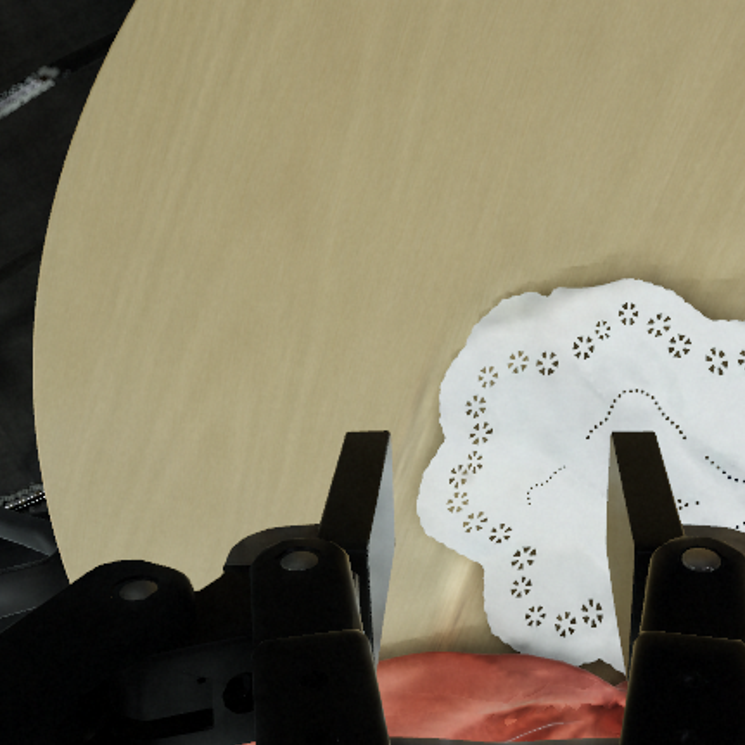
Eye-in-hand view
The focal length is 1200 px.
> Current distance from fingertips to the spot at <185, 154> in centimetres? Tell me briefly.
43.9 centimetres in a straight line.
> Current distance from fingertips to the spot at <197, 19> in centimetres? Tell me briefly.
42.9 centimetres in a straight line.
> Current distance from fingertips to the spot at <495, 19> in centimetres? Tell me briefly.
39.7 centimetres in a straight line.
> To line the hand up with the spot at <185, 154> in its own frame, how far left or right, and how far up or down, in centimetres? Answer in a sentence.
It's 15.0 centimetres to the left and 3.5 centimetres down in the gripper's frame.
